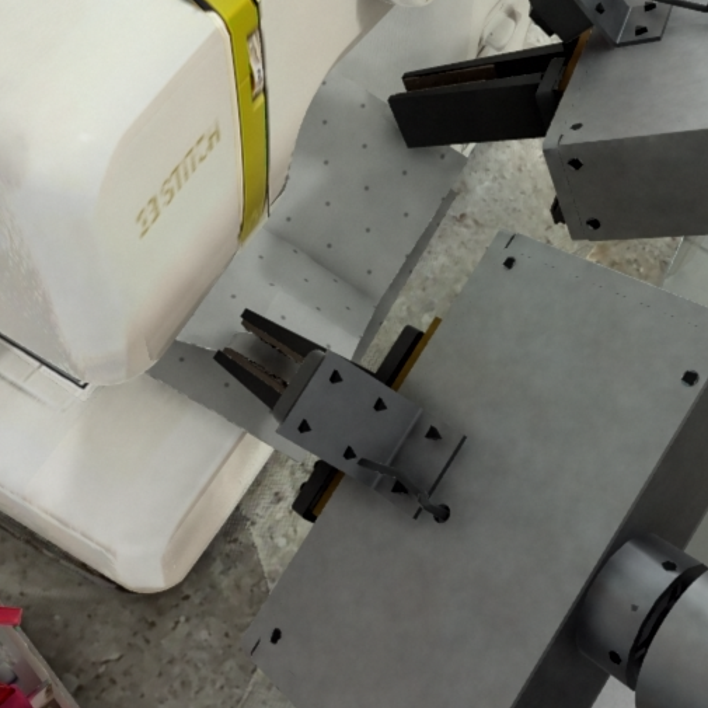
depth check: the point at (450, 572) vs the point at (307, 290), which is farther The point at (307, 290), it's more distant.
depth check: the point at (13, 377) vs the point at (39, 219), which is farther The point at (13, 377), it's more distant.
depth check: the point at (630, 77) vs the point at (474, 656), which is farther The point at (630, 77), it's more distant.
What's the distance from my viewpoint to the point at (6, 90)? It's roughly 8in from the lens.
